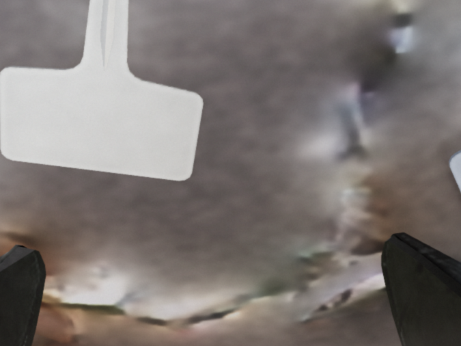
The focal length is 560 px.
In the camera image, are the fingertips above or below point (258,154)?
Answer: below
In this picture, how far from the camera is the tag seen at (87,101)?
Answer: 0.176 metres
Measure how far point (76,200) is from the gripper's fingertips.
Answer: 0.076 metres
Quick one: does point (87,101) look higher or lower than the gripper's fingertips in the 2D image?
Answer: higher
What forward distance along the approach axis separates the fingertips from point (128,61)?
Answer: 0.057 metres
